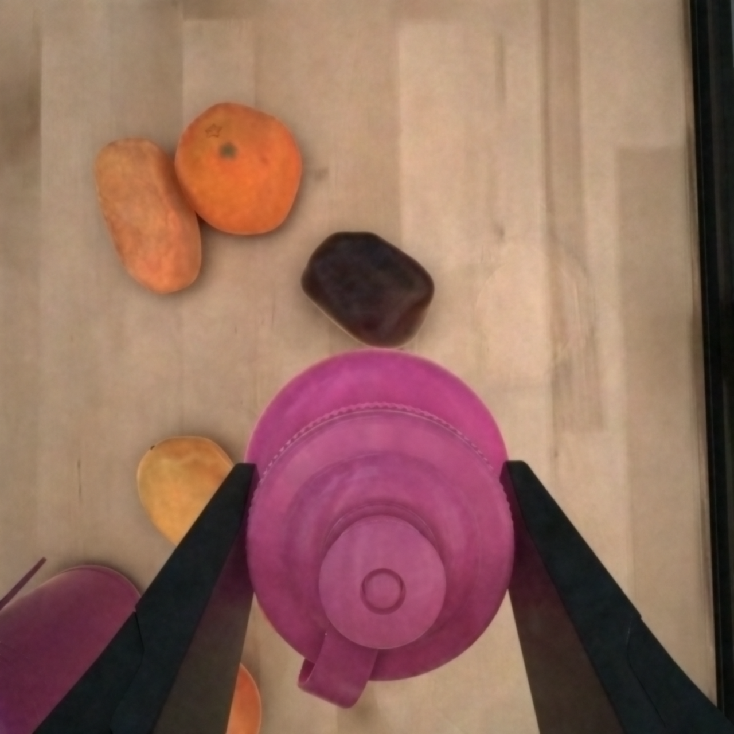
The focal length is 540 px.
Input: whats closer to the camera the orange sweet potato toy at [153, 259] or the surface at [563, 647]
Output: surface at [563, 647]
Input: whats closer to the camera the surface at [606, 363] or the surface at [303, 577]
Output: surface at [303, 577]
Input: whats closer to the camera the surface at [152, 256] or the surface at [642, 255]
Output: surface at [152, 256]
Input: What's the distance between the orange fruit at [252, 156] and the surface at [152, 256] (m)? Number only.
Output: 0.078
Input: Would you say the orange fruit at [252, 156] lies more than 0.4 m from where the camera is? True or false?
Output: False.
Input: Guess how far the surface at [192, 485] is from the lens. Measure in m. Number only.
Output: 0.295
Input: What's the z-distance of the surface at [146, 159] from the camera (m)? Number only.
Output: 0.303
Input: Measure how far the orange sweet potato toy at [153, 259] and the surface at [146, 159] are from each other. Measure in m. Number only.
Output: 0.057
